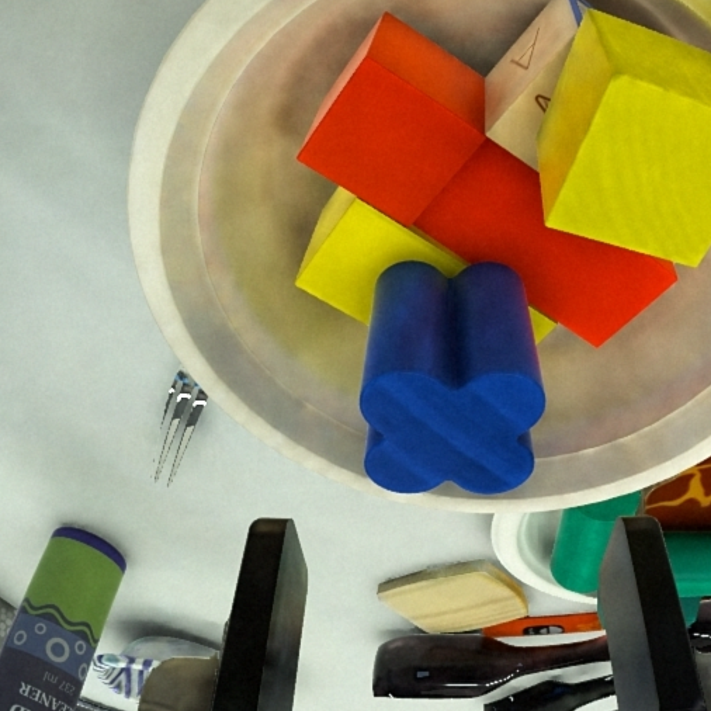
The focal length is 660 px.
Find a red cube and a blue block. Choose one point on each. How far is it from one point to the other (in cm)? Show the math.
Red cube: pixel (403, 118), depth: about 13.0 cm
Blue block: pixel (475, 347), depth: about 12.7 cm
Gap across the image: about 4.8 cm
Depth gap = 13.0 - 12.7 = 0.3 cm
Total distance = sqrt(gap across the image^2 + depth gap^2) = sqrt(4.8^2 + 0.3^2) = 4.8 cm
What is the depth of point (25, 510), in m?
0.330
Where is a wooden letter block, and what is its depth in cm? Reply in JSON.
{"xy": [538, 48], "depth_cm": 13.0}
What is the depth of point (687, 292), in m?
0.173
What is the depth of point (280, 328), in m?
0.174
